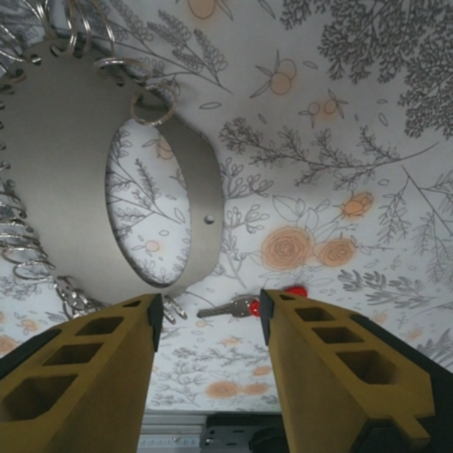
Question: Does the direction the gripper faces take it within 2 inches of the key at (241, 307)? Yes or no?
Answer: no

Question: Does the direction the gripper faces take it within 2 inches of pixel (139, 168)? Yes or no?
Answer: no

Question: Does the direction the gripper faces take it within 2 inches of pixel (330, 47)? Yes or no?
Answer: no

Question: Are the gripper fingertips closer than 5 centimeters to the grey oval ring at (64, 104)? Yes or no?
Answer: no

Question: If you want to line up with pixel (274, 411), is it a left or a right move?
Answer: Right, that's it.

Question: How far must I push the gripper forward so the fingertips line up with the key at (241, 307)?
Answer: The key at (241, 307) is 56 millimeters ahead.

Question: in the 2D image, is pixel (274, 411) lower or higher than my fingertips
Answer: Pixel (274, 411) is lower in the 2D image.

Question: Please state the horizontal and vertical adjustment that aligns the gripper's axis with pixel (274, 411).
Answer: Go 76 millimeters right and 277 millimeters down.

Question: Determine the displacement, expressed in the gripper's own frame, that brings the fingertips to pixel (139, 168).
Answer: The gripper should go 41 millimeters left, 50 millimeters up and 53 millimeters forward.

